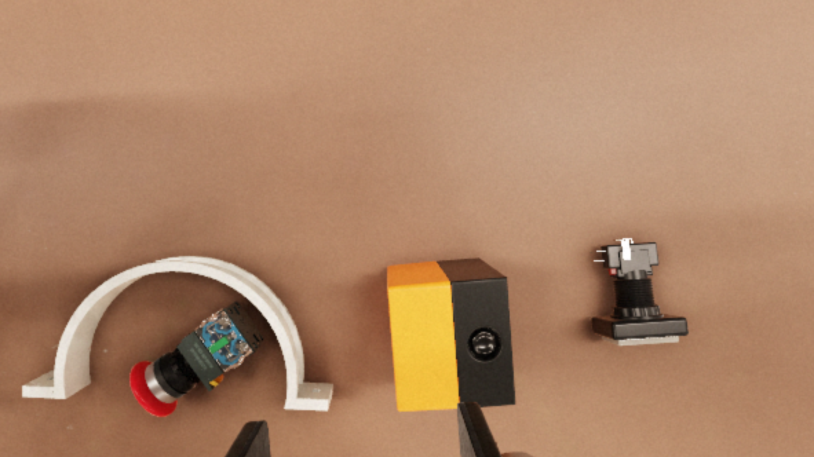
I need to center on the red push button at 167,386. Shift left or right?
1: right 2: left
2
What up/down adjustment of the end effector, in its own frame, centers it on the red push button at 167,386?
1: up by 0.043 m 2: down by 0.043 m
2
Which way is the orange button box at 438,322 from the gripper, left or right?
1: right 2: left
1
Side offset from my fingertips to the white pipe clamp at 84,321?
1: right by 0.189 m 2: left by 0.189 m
2
